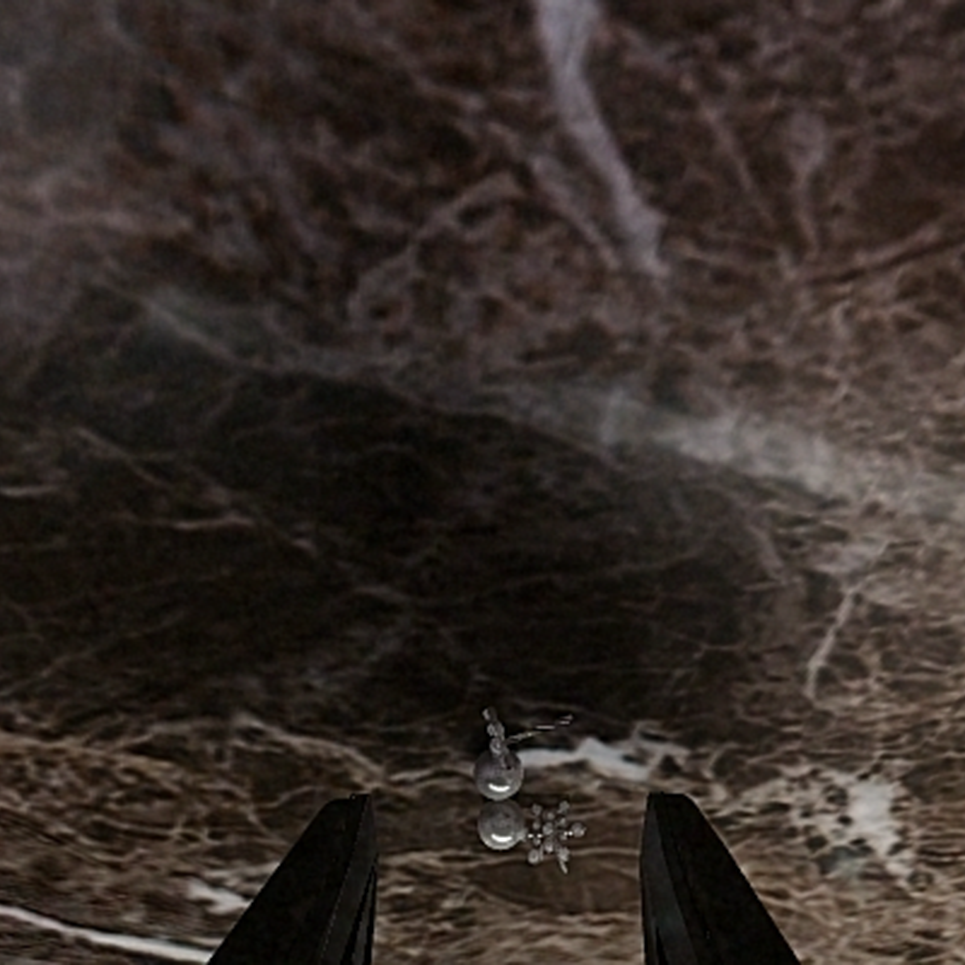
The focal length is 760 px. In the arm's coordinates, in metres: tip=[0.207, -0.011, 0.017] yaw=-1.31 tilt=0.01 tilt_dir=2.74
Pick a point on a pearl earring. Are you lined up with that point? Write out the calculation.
Pearl earring: pixel (498, 770)
Where the gripper would land: (508, 759)
Gap right in the picture ~ -0.002 m
Gap up in the picture ~ 0.000 m
Picture right, in the arm's axes = (cos(yaw), sin(yaw)) = (cos(-1.31), sin(-1.31)) = (0.258, -0.966)
Picture up, in the arm's axes = (-sin(yaw), cos(yaw)) = (0.966, 0.258)
Move = gap right * picture right + gap up * picture up = -0.002 * (0.258, -0.966) + 0.000 * (0.966, 0.258) = (-0.001, 0.002) m
New position = tip + move = (0.207, -0.011) + (-0.001, 0.002) = (0.206, -0.009) m
Distance to move = sqrt((-0.001)**2 + 0.002**2) = 0.002 m
Lined up (within 0.02 m)? 0.002 < 0.02, so yes
